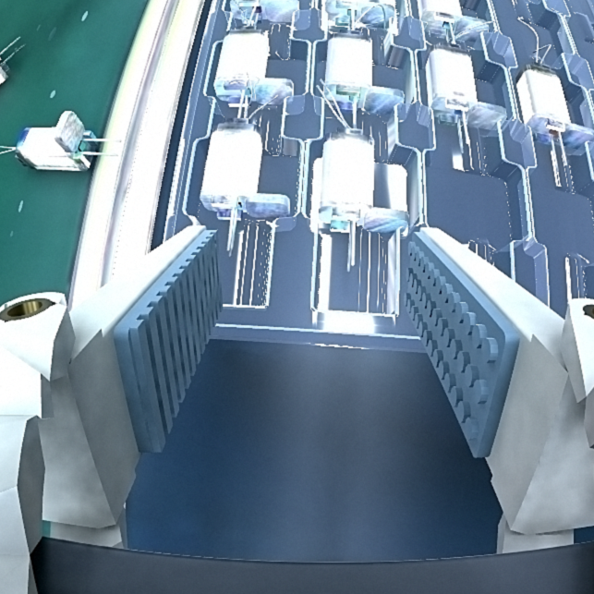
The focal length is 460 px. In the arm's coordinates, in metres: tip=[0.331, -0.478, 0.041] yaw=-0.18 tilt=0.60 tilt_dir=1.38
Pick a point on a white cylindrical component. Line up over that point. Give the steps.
White cylindrical component: at (69, 151)
Where the gripper would land: (309, 341)
Offset right in the image ≈ -0.127 m
Offset up in the image ≈ 0.100 m
Image right, in the arm's axes = (cos(yaw), sin(yaw)) = (cos(-0.18), sin(-0.18)) = (0.984, -0.179)
Image up, in the arm's axes = (-sin(yaw), cos(yaw)) = (0.179, 0.984)
Move = offset right × image right + offset up × image up = -0.127 × (0.984, -0.179) + 0.100 × (0.179, 0.984) = (-0.107, 0.121) m
Target = tip + move = (0.331, -0.478) + (-0.107, 0.121) = (0.224, -0.357) m
Length of the move = √((-0.107)² + 0.121²) = 0.162 m
Lined up before moving (within 0.02 m)? 0.162 ≥ 0.02, so no
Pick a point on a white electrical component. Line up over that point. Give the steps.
White electrical component: at (355, 188)
Where the gripper would land: (309, 341)
Offset right in the image ≈ 0.020 m
Offset up in the image ≈ 0.067 m
Image right, in the arm's axes = (cos(yaw), sin(yaw)) = (cos(-0.18), sin(-0.18)) = (0.984, -0.179)
Image up, in the arm's axes = (-sin(yaw), cos(yaw)) = (0.179, 0.984)
Move = offset right × image right + offset up × image up = 0.020 × (0.984, -0.179) + 0.067 × (0.179, 0.984) = (0.032, 0.062) m
Target = tip + move = (0.331, -0.478) + (0.032, 0.062) = (0.363, -0.416) m
Length of the move = √(0.032² + 0.062²) = 0.070 m
Lined up before moving (within 0.02 m)? 0.070 ≥ 0.02, so no
